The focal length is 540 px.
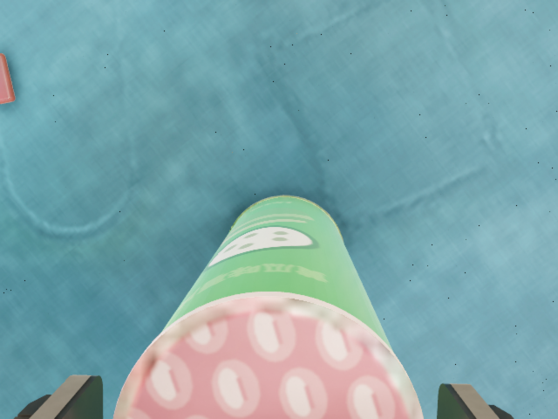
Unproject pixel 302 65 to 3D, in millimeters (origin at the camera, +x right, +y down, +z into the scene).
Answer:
(13, -81, 307)

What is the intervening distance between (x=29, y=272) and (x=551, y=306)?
0.309 metres

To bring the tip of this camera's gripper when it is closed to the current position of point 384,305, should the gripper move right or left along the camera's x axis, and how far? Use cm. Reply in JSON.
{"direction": "right", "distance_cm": 6.4}

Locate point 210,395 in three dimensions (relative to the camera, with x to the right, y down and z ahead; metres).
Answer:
(-0.015, 0.041, 0.119)

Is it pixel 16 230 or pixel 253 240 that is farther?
pixel 16 230

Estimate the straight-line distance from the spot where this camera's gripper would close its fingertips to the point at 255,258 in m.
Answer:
0.040

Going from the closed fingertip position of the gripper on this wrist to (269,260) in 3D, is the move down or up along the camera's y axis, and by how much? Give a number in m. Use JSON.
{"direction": "up", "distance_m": 0.037}

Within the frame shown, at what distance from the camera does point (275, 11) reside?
30.5 centimetres

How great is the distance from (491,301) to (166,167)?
0.206m

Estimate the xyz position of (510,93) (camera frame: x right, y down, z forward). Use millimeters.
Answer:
(131, -66, 307)

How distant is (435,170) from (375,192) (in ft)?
0.120

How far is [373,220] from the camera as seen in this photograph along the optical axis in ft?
1.035

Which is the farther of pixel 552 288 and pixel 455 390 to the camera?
pixel 552 288

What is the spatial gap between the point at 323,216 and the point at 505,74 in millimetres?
134

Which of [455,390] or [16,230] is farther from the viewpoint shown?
[16,230]

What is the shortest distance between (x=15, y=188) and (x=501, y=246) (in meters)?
0.286

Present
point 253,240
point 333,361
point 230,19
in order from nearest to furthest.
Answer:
point 333,361
point 253,240
point 230,19

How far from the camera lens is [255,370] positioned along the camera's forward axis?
0.118 meters

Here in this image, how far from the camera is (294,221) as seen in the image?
22.6 centimetres

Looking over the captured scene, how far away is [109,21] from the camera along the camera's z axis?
12.05 inches

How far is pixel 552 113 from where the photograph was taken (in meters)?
0.308

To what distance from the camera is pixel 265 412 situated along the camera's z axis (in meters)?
0.119

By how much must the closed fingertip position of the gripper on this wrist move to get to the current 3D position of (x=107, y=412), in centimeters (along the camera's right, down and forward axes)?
(-10.2, 7.1, 18.4)

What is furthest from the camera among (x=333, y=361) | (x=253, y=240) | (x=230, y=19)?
(x=230, y=19)

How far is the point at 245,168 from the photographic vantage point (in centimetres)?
31.3

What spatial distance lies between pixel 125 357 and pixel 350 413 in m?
0.237

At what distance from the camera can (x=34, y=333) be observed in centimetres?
32.4
